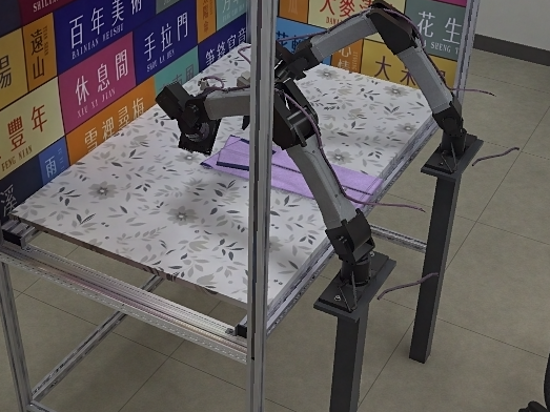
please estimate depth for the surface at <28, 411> ~2.43 m
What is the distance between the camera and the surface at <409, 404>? ~2.68 m
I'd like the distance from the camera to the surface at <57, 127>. ~2.24 m
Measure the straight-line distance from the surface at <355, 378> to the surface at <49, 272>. ~0.75 m
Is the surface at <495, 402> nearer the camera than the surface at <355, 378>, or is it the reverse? The surface at <355, 378>
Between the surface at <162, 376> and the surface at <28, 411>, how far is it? ~0.45 m
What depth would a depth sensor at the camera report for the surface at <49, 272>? ~2.05 m
